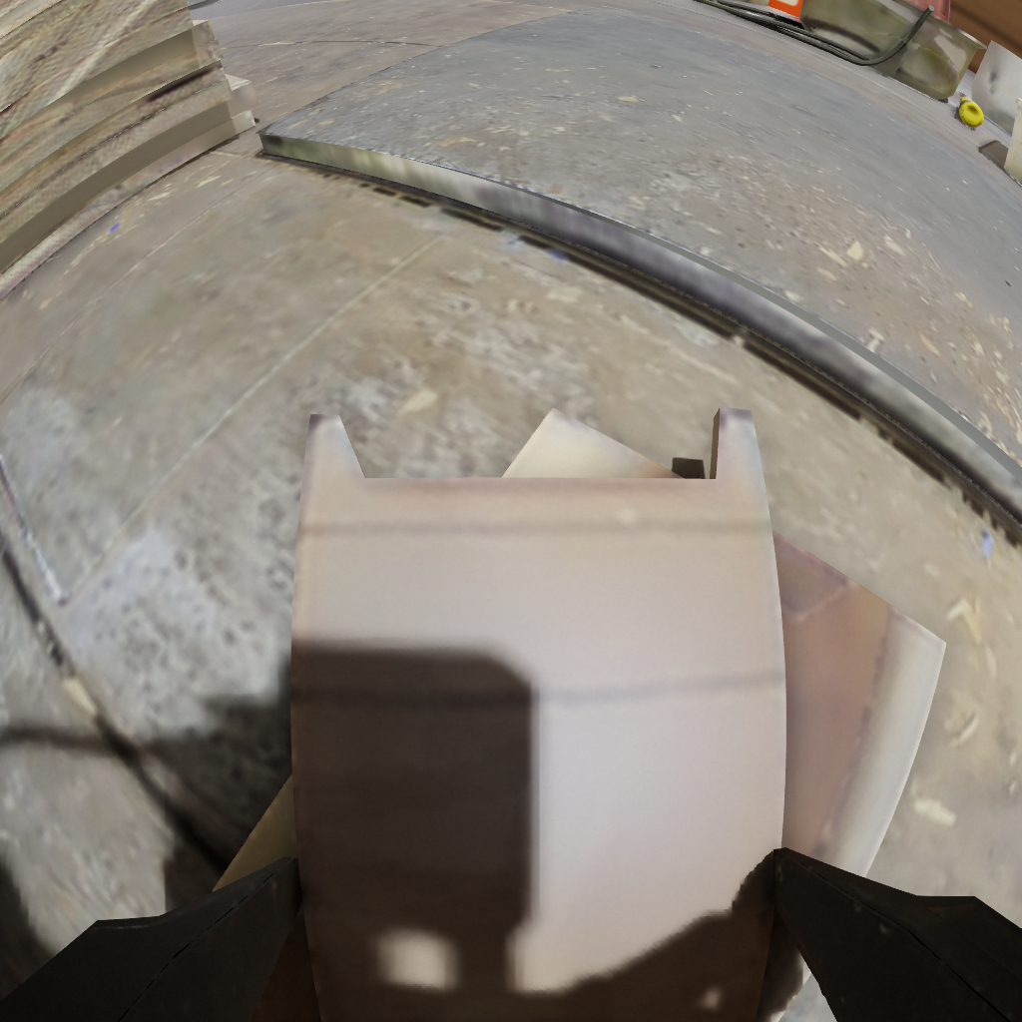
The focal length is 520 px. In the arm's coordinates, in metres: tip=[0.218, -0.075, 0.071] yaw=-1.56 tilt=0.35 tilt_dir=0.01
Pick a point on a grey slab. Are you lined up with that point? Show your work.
Grey slab: pixel (811, 158)
Spot straight below the gripper: (537, 869)
Offset right in the image ≈ 0.128 m
Offset up in the image ≈ 0.235 m
Image right, in the arm's axes = (cos(yaw), sin(yaw)) = (cos(-1.56), sin(-1.56)) = (0.011, -1.000)
Image up, in the arm's axes = (-sin(yaw), cos(yaw)) = (1.000, 0.011)
Move = offset right * image right + offset up * image up = 0.128 * (0.011, -1.000) + 0.235 * (1.000, 0.011) = (0.236, -0.125) m
New position = tip + move = (0.218, -0.075) + (0.236, -0.125) = (0.454, -0.200) m
Length of the move = sqrt(0.236^2 + (-0.125)^2) = 0.267 m
Lined up (within 0.02 m)? 0.267 >= 0.02, so no
